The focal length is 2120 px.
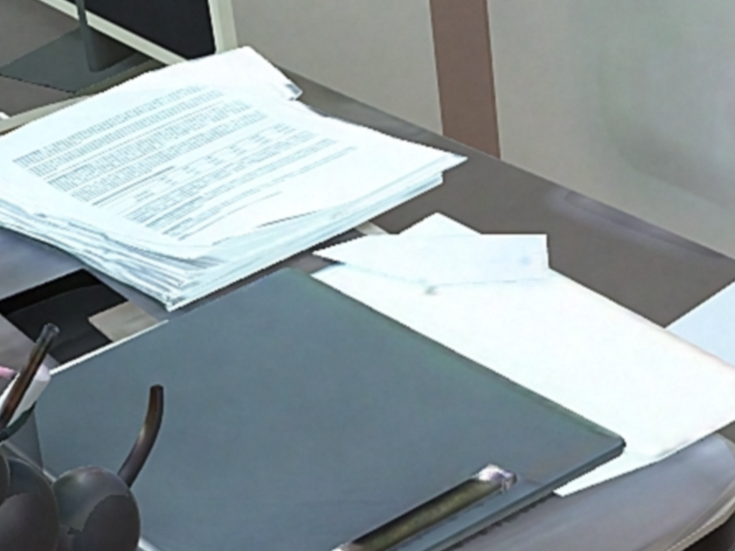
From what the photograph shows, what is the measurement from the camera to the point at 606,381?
121.2cm

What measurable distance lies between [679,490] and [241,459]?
9.42 inches

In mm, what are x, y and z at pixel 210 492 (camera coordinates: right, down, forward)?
(-85, 118, 1144)

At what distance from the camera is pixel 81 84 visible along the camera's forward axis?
2.001m

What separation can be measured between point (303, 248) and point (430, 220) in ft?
0.286

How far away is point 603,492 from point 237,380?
24.3 centimetres

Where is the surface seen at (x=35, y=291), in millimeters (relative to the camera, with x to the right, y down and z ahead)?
(-232, 11, 1476)

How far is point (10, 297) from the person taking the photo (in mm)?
1466

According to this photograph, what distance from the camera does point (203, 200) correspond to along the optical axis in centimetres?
144.3

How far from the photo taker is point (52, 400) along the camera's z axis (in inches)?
49.22

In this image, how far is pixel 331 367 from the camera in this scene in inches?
49.00

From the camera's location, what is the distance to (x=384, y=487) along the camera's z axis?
1.129 metres

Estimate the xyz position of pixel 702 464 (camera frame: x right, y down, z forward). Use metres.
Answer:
(0.178, 0.101, 1.132)

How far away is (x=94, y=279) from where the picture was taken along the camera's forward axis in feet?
4.894

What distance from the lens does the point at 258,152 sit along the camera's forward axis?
1.500m
